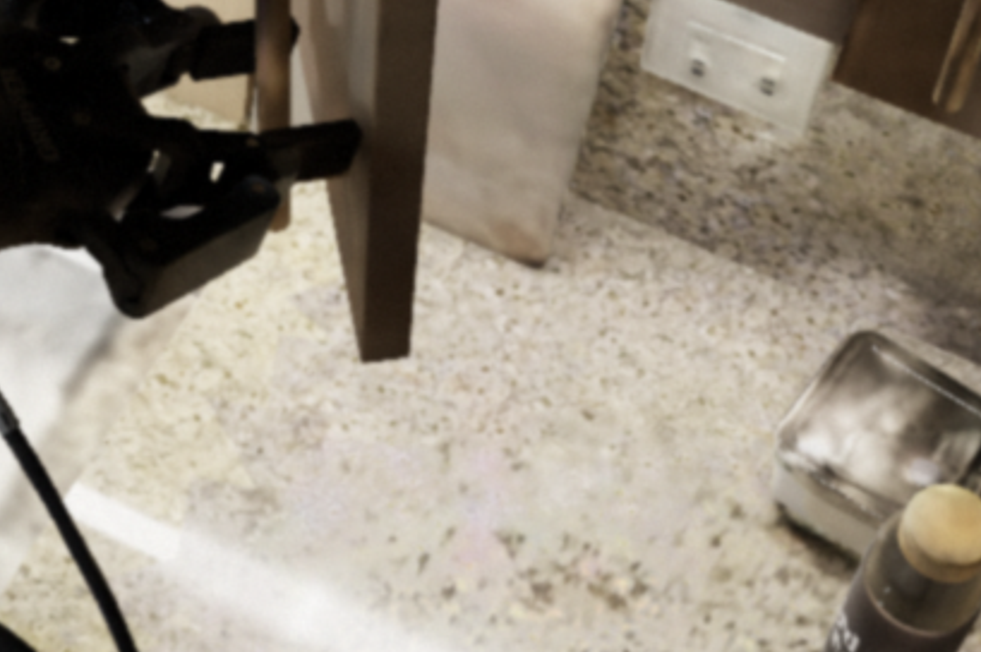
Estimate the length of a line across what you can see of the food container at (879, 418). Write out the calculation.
True span ≈ 12.9 cm
Edges: (829, 534), (939, 369)
Apparent span = √((939 − 829)² + (534 − 369)²) = 198 px
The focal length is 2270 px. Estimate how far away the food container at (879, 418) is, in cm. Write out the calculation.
Distance from the camera = focal length × true span / apparent span = 2270 × 12.9 / 198 = 147.9 cm
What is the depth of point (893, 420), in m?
1.448
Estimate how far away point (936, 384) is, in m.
1.464
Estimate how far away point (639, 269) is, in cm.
159.6
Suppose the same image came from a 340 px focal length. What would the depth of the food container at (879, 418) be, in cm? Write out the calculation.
Distance from the camera = focal length × true span / apparent span = 340 × 12.9 / 198 = 22.2 cm
